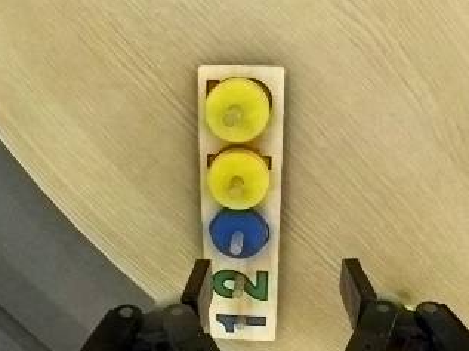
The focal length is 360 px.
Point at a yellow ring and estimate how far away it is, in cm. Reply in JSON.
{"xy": [224, 172], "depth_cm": 20.8}
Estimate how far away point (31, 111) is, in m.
0.239
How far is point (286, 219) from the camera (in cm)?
25.1
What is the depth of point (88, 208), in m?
0.255
